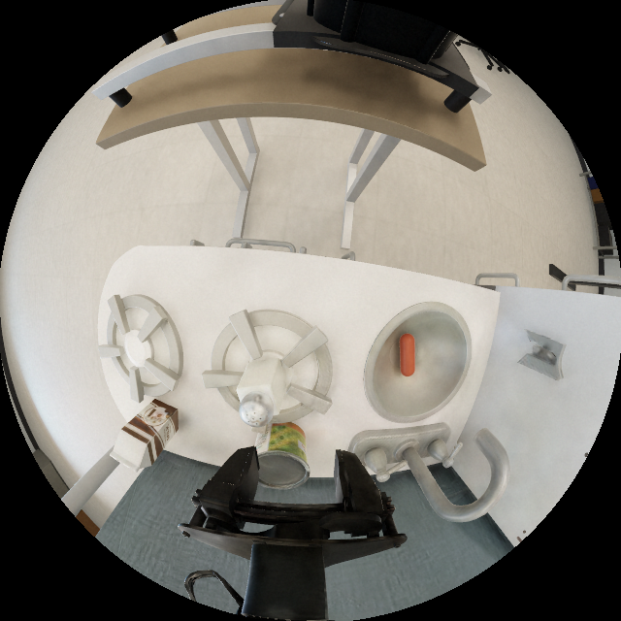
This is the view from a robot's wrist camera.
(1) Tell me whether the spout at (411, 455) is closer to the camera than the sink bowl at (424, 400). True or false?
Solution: true
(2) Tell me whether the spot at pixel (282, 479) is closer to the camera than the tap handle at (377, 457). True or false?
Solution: true
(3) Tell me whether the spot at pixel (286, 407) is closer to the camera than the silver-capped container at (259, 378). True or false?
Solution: false
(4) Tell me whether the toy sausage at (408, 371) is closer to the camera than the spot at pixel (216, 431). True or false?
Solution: false
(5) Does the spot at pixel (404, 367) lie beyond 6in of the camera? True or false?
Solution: true
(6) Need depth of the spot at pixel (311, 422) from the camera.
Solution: about 0.233m
